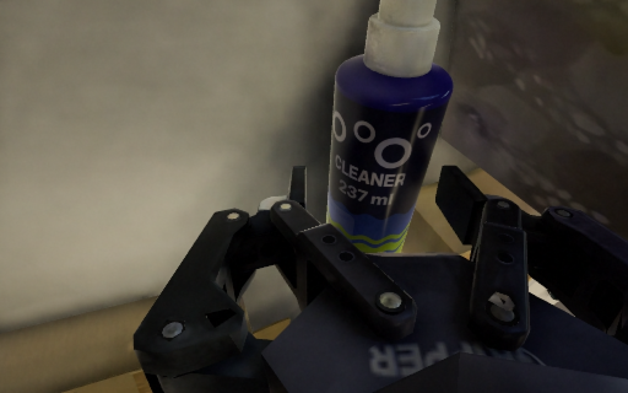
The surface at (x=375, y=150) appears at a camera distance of 5.6 in.
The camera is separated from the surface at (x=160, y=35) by 4.8 in.
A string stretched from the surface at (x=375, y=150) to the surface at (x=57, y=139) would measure 5.0 in.
